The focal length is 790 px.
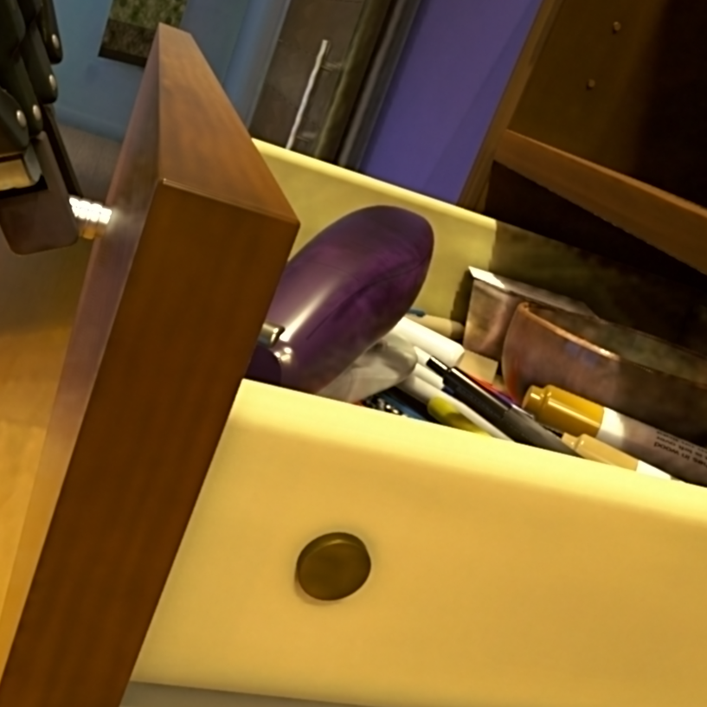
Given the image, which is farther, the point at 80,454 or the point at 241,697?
the point at 241,697

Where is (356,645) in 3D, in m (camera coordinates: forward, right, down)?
(0.153, 0.001, 0.055)

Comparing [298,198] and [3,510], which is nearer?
[298,198]

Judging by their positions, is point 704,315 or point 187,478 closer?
point 187,478

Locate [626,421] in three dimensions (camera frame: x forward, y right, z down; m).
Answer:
(0.324, 0.111, 0.027)

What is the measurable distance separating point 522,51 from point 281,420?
38.0cm

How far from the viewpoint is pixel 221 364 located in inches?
3.72

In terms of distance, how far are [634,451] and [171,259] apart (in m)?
0.274

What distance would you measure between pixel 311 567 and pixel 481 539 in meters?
0.032

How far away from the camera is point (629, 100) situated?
0.449 metres

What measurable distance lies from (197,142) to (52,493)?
5.4 centimetres

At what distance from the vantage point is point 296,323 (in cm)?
22.7

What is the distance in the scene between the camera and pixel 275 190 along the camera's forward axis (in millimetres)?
100

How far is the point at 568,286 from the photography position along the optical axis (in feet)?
1.531

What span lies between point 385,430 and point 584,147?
0.368 meters

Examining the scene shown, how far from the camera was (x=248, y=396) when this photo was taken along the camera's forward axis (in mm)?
129

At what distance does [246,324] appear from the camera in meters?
0.093

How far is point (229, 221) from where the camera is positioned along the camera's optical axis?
0.286ft

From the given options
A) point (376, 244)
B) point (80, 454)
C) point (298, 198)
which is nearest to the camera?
point (80, 454)

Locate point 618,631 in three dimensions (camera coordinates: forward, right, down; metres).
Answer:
(0.168, 0.055, 0.057)

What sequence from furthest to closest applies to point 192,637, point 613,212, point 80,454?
point 613,212 > point 192,637 > point 80,454

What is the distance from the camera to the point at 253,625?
14.5cm

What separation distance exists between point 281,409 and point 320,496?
0.058 feet
